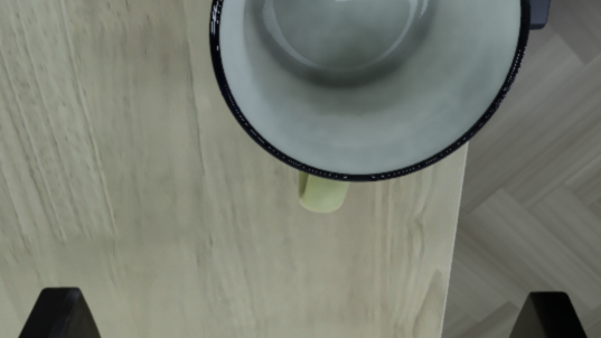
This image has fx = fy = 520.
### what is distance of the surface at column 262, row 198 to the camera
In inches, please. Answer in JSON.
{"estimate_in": 11.1}

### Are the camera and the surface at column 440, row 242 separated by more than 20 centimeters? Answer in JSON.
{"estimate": true}

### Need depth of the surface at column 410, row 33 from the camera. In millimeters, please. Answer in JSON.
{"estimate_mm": 231}

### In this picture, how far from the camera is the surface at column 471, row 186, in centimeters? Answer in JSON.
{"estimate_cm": 109.9}

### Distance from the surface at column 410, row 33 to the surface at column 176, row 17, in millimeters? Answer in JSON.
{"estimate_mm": 105}

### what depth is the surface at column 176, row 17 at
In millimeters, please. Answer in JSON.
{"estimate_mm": 235}

